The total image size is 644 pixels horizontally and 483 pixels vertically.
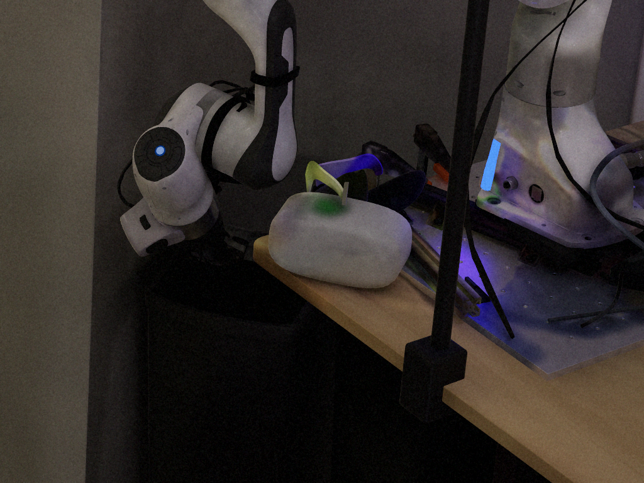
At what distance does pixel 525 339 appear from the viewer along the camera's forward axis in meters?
2.734

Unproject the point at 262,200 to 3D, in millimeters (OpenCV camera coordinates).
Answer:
(-87, -60, 3503)

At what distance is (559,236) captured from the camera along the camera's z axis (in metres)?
2.873

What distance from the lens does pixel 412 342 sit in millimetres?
2660

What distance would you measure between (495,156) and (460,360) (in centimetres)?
36.8

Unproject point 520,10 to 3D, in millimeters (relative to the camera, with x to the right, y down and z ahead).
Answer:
(239, -279, 2892)

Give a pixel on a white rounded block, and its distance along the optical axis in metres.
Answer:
[300, 243], 2.812 metres

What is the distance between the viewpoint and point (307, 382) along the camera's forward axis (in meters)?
3.555

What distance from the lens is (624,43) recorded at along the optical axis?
3.481m

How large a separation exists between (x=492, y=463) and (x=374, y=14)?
0.703 meters

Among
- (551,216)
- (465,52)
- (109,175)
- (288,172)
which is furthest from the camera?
(109,175)

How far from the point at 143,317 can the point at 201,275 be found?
137 mm

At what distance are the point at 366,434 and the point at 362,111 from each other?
0.515 m

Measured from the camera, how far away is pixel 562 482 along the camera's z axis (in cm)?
252.3

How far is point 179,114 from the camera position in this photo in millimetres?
3094

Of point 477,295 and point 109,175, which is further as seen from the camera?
point 109,175

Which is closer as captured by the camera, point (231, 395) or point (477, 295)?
point (477, 295)

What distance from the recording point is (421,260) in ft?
9.302
